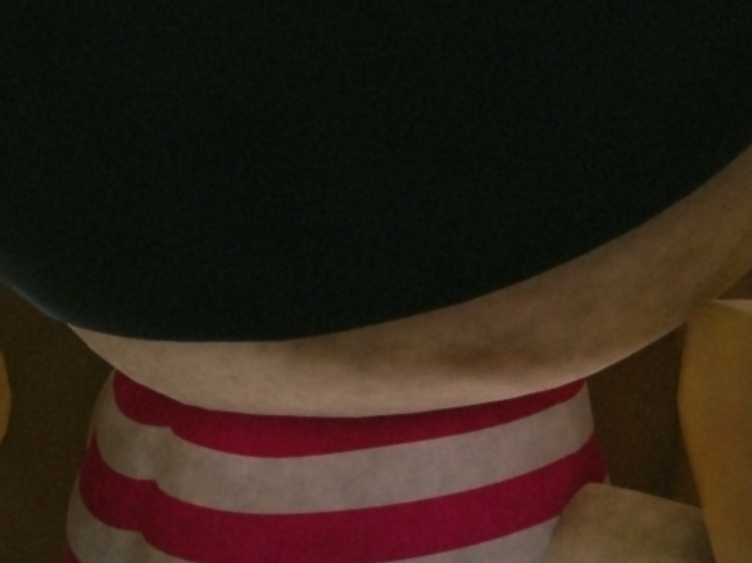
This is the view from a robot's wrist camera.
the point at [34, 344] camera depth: 7 in.
